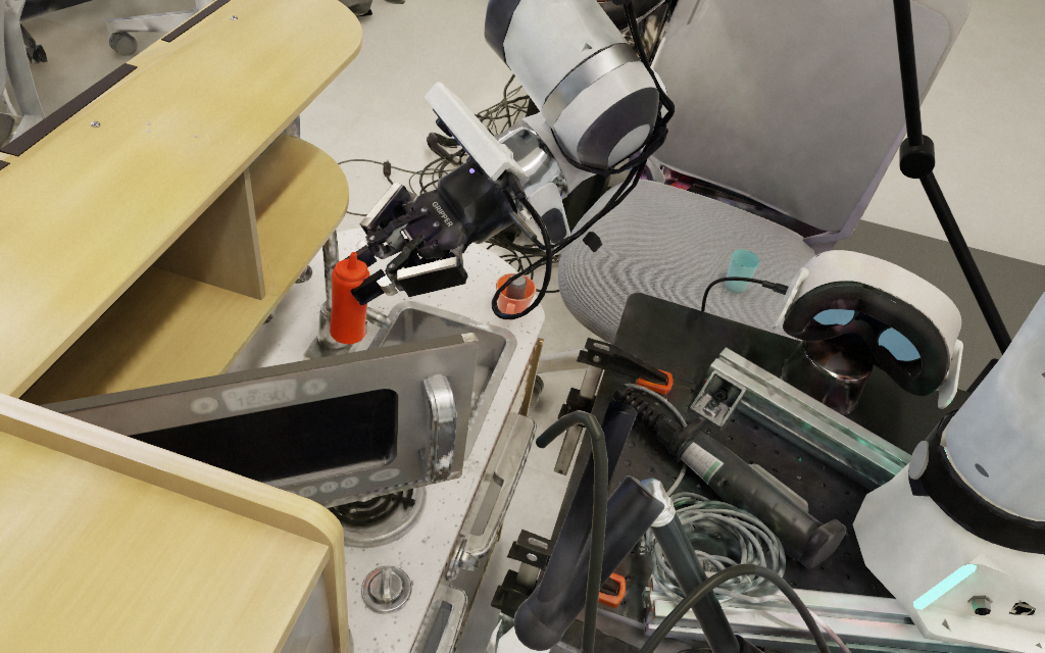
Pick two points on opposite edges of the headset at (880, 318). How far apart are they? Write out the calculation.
True size ≈ 19.1 cm
Opposite edges: (793, 277), (961, 357)
Apparent size = sqrt((961 - 793)^2 + (357 - 277)^2) = 186 px
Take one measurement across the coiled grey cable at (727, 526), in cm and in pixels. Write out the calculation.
True size ≈ 11.6 cm
Opposite edges: (677, 493), (785, 565)
Apparent size = sqrt((785 - 677)^2 + (565 - 493)^2) = 130 px
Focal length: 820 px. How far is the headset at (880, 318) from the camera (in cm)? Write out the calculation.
Distance from the camera = focal length * true size / apparent size = 820 * 19.1 / 186 = 84.2 cm
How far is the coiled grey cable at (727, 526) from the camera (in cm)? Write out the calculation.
Distance from the camera = focal length * true size / apparent size = 820 * 11.6 / 130 = 73.2 cm
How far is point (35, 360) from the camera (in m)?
0.512
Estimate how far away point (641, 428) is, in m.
0.876
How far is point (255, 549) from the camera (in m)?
0.422
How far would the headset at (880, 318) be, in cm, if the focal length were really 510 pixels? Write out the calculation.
Distance from the camera = focal length * true size / apparent size = 510 * 19.1 / 186 = 52.4 cm
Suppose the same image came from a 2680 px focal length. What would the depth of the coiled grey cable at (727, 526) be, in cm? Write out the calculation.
Distance from the camera = focal length * true size / apparent size = 2680 * 11.6 / 130 = 239.1 cm
